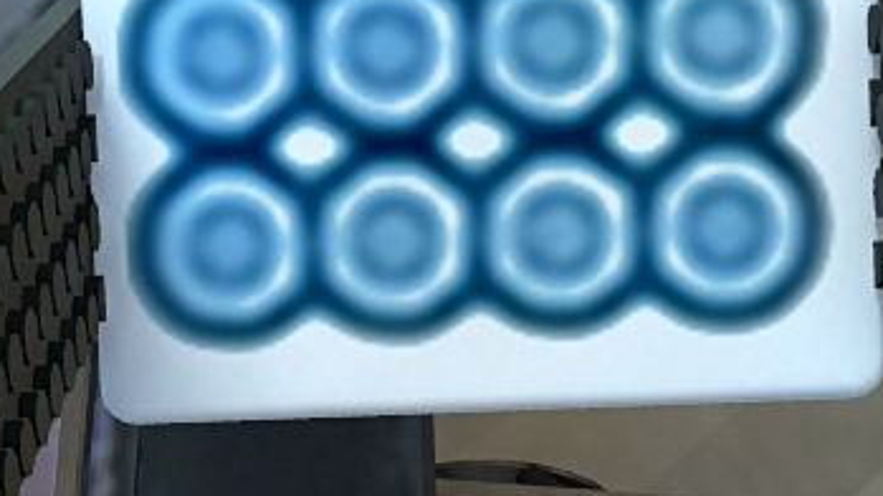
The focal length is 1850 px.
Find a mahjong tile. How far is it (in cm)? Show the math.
Position in the image: (388, 178)
Edges: (96, 140), (870, 112)
Apparent size = sqrt((870 - 96)**2 + (140 - 112)**2) = 775 px
Real size ~ 5.0 cm
Depth = focal length * real size / apparent size = 1850 * 5.0 / 775 = 11.9 cm
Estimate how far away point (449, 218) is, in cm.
11.9
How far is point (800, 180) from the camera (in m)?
0.12
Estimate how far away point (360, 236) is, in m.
0.12
